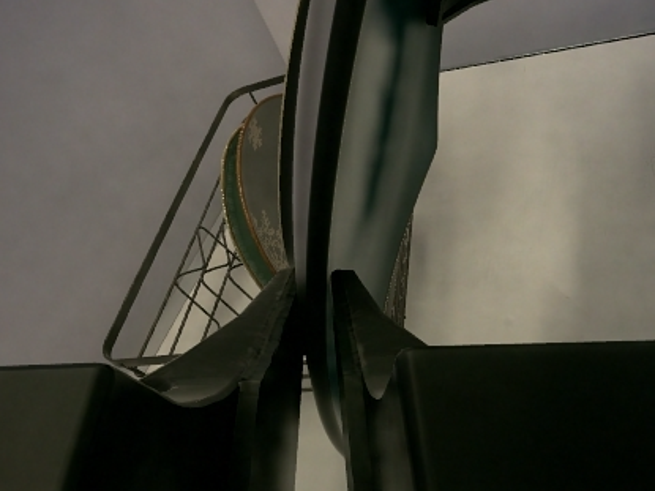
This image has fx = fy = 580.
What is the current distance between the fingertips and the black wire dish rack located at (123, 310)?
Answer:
My estimate: 41.5 centimetres.
